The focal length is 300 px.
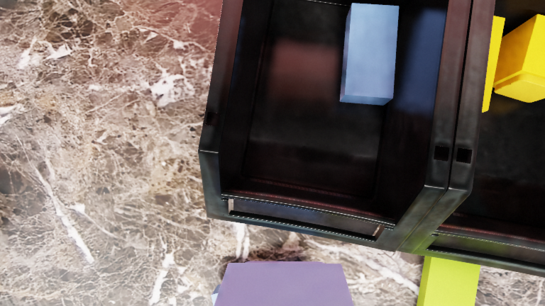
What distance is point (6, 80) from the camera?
23.9 cm

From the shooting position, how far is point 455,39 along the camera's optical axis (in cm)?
14.4

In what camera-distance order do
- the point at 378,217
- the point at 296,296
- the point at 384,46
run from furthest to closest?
1. the point at 384,46
2. the point at 378,217
3. the point at 296,296

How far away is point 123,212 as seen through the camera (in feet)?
0.74

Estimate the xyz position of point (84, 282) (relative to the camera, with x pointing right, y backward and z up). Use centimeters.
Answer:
(-13.9, -22.2, -9.6)

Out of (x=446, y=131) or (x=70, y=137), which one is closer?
(x=446, y=131)

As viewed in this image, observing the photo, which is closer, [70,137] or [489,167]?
[489,167]

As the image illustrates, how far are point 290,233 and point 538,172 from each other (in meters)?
0.18

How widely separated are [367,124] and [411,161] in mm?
66

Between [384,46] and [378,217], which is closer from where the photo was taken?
[378,217]

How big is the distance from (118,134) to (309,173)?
0.15 metres

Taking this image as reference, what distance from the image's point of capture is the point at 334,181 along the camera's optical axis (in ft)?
0.71

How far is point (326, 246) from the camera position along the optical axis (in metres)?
0.22

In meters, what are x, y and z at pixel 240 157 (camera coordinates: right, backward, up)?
(-0.022, -0.207, -0.003)

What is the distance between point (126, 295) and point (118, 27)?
205 mm

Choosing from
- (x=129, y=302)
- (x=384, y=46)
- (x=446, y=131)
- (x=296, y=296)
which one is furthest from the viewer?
(x=129, y=302)

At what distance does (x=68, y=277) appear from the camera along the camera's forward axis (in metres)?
0.22

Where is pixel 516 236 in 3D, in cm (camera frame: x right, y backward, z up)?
(14.3, -17.6, -4.9)

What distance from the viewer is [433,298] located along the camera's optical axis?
195mm

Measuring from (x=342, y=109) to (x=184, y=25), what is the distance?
0.14 meters

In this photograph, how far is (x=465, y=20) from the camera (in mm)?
144

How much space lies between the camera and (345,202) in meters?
0.19

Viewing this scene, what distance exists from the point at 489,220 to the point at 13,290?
1.133 ft
